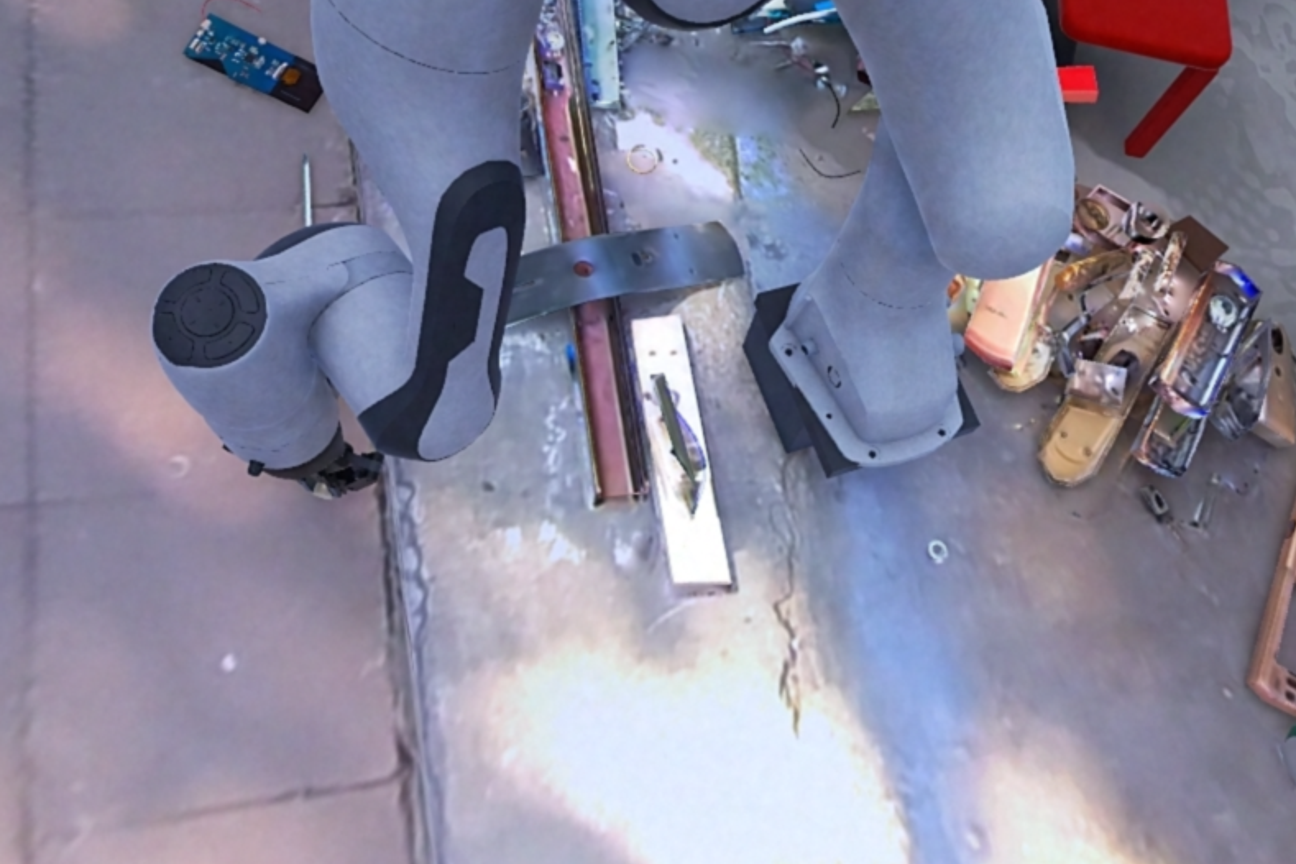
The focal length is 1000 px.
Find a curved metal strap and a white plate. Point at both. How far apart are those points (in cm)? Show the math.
Curved metal strap: pixel (667, 245), depth ≈ 116.5 cm
White plate: pixel (666, 432), depth ≈ 109.3 cm
Offset in the image plane ≈ 22.4 cm
Depth offset = 116.5 - 109.3 = 7.2 cm
Total distance = sqrt(offset in the image plane^2 + depth offset^2) = sqrt(22.4^2 + 7.2^2) = 23.5 cm
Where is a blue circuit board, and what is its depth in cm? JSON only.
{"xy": [255, 63], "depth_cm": 107.5}
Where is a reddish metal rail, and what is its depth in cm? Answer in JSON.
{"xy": [575, 194], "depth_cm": 117.3}
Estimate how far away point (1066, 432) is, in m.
1.19
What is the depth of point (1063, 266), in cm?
121.0
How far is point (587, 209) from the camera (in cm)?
117.0
